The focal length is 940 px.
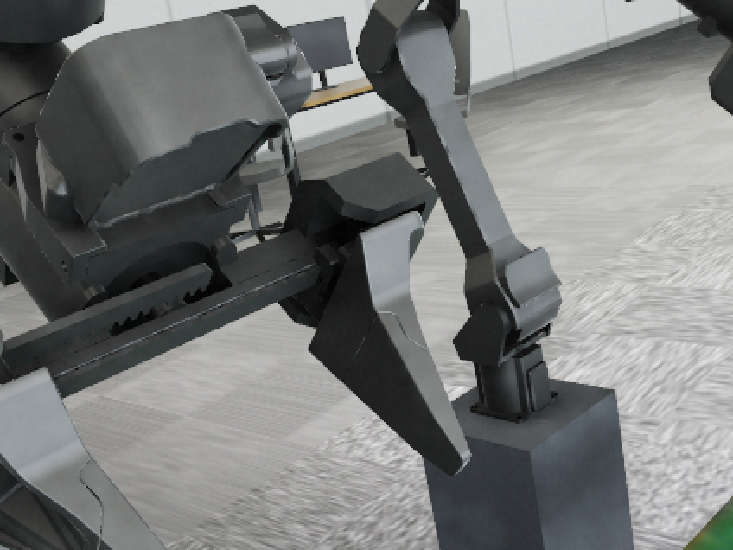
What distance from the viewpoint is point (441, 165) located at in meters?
0.859

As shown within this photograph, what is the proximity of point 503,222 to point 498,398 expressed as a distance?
0.550ft

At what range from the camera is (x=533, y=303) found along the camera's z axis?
84.7 centimetres

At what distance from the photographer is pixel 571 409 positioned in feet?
2.909

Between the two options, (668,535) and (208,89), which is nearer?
(208,89)

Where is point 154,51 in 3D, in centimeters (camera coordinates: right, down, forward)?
(-4.9, -5.2, 22.3)

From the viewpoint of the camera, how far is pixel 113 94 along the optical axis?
216 millimetres

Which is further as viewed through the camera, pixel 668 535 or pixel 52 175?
pixel 668 535

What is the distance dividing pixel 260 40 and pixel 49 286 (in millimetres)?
90

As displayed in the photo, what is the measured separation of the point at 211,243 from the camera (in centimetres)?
28.2

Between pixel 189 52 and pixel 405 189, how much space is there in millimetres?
95

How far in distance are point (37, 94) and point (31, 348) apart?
8.4 centimetres

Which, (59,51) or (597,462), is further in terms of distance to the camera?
(597,462)

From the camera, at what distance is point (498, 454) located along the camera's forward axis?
2.791ft

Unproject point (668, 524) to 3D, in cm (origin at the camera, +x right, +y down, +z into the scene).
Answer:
(66.5, 55.1, 204.3)

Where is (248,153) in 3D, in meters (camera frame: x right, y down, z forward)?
(-0.032, -0.033, 0.258)

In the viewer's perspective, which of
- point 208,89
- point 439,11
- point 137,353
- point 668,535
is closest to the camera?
point 208,89

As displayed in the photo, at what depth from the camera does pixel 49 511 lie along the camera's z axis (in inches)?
9.30

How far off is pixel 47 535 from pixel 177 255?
0.088m

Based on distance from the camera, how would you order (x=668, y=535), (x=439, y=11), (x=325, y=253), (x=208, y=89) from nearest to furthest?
(x=208, y=89), (x=325, y=253), (x=439, y=11), (x=668, y=535)

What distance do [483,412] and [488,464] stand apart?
0.189 feet

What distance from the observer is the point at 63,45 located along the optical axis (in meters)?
0.309

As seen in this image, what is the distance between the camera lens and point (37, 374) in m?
0.219
